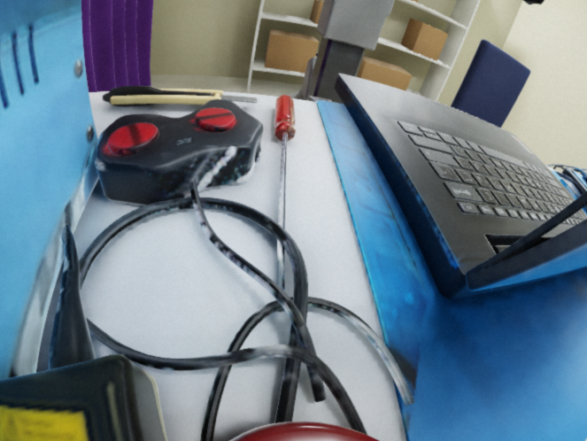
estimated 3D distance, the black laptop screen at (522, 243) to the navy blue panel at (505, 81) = 145.0 cm
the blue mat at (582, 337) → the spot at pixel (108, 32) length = 144.8 cm
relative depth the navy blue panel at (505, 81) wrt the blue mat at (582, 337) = 83.5 cm
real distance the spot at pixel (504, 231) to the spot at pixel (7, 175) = 23.4 cm
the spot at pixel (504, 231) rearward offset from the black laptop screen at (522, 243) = 6.1 cm
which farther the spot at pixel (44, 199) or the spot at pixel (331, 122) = the spot at pixel (331, 122)
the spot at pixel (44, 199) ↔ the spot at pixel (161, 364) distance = 7.5 cm
